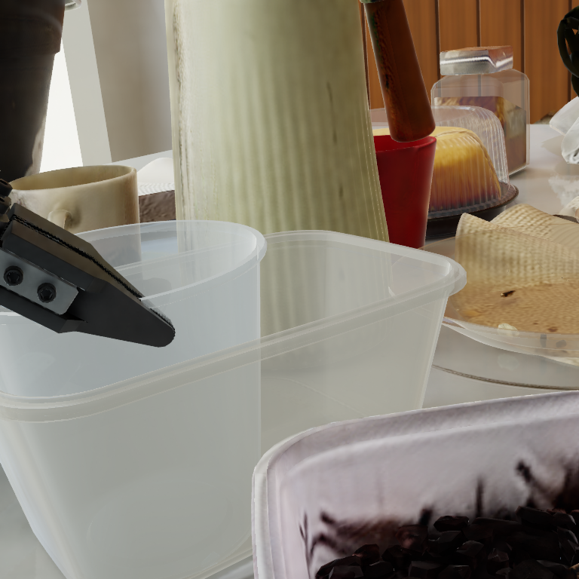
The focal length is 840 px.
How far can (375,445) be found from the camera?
0.267 m

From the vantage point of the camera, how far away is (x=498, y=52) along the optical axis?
37.38 inches

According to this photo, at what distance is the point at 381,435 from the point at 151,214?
26.34 inches

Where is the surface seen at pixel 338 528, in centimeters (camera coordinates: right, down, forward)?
(1.5, 7.6, 26.7)

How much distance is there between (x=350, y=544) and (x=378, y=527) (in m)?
0.011

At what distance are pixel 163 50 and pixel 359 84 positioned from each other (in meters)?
1.497

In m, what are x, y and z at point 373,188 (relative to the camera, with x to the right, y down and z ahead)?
(0.049, -0.059, 0.495)

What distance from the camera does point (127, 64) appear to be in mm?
1814

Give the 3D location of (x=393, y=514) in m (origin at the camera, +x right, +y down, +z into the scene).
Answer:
(0.033, 0.072, 0.271)

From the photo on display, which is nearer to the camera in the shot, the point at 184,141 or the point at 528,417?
the point at 528,417

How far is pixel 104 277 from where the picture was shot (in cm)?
24.5

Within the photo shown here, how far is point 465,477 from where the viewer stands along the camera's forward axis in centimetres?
27.2

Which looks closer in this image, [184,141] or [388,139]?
[184,141]

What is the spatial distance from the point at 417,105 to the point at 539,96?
878mm

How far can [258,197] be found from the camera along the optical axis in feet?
1.511

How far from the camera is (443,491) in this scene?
0.271 metres

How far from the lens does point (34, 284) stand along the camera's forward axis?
0.767 feet

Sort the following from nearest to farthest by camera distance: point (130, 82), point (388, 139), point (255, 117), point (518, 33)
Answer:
point (255, 117), point (388, 139), point (518, 33), point (130, 82)

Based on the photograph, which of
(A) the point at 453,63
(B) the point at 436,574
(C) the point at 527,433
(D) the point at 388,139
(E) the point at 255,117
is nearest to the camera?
(B) the point at 436,574

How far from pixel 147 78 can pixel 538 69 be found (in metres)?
0.886

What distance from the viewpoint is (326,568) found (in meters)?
0.257

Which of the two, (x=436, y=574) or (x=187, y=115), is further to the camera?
(x=187, y=115)
